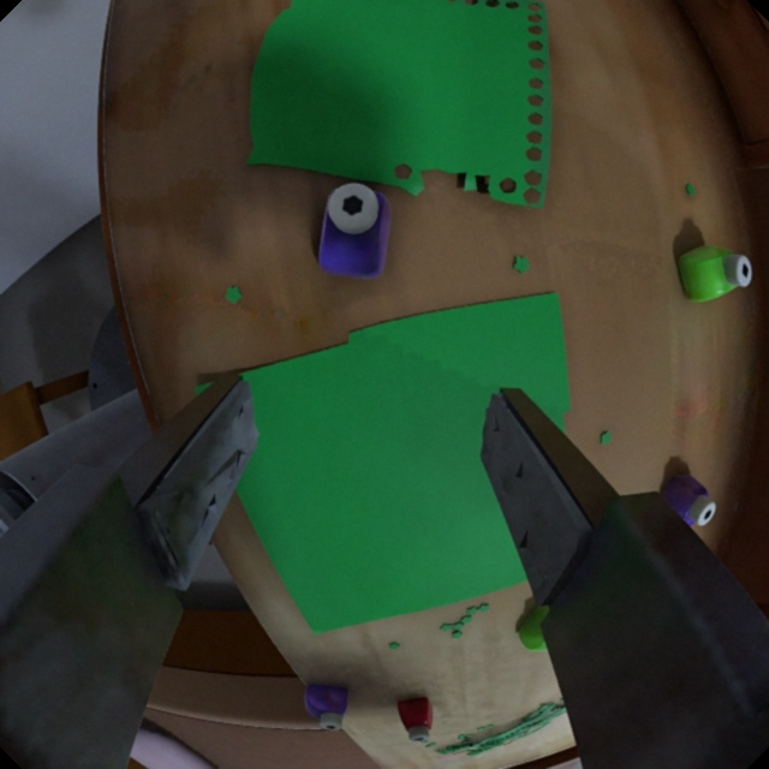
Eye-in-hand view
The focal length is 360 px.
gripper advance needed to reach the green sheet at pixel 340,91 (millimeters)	92
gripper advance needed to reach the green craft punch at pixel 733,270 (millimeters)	56
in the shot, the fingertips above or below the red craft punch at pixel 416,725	above
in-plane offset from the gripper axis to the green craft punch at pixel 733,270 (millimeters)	right 168, up 41
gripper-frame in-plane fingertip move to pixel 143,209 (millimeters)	left 105, up 58
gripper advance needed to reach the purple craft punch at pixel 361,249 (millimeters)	61
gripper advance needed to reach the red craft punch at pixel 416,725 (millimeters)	9
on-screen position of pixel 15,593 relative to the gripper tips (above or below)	below
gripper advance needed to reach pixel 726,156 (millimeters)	99
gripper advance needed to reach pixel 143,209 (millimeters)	86
